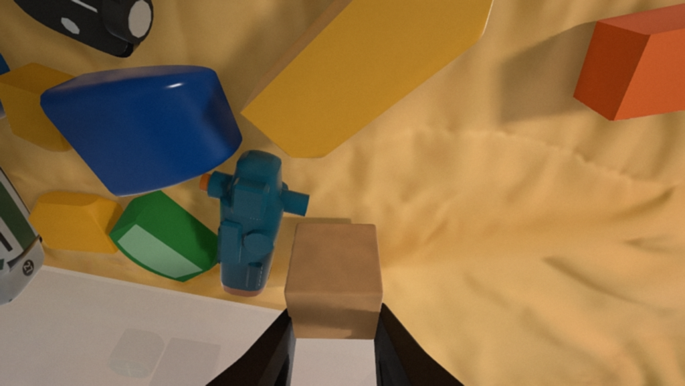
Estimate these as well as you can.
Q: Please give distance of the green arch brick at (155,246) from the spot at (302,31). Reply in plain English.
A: The segment joining the green arch brick at (155,246) and the spot at (302,31) has a length of 9.0 centimetres.
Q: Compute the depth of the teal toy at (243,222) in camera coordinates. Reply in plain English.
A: The teal toy at (243,222) is at a depth of 9.3 centimetres.
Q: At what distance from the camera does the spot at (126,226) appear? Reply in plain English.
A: Looking through the camera, the spot at (126,226) is about 9.9 centimetres away.
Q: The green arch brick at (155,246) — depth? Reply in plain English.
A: In camera coordinates, the green arch brick at (155,246) has a depth of 10.6 centimetres.
